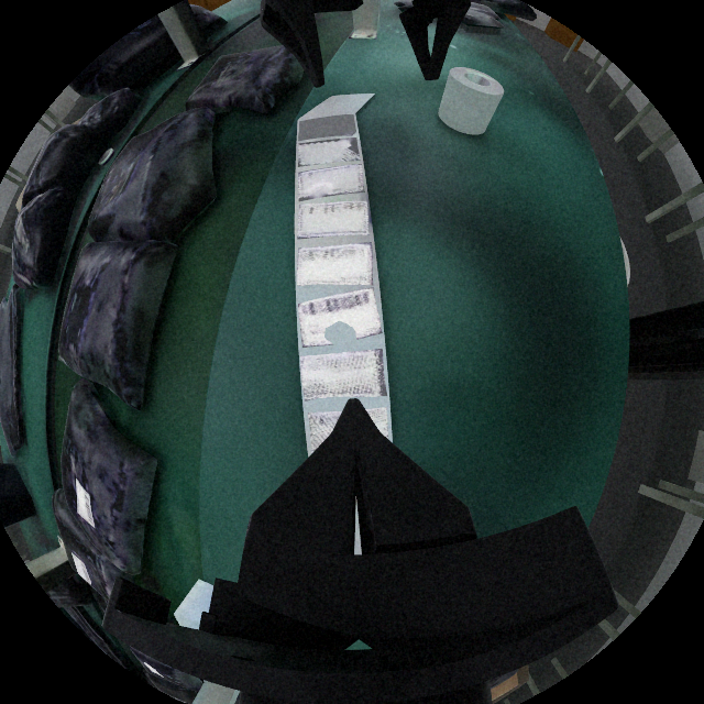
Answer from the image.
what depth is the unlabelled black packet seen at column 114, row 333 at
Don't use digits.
one hundred eighty-one millimetres

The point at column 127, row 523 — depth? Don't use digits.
one hundred seventy-four millimetres

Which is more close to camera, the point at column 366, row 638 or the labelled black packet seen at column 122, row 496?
the point at column 366, row 638

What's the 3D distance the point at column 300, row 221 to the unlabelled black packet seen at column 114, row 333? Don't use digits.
two hundred millimetres

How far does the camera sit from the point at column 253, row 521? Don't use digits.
forty-one millimetres

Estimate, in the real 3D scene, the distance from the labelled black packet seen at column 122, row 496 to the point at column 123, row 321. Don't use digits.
one hundred seventy-six millimetres

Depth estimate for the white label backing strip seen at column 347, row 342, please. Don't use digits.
one hundred ninety millimetres

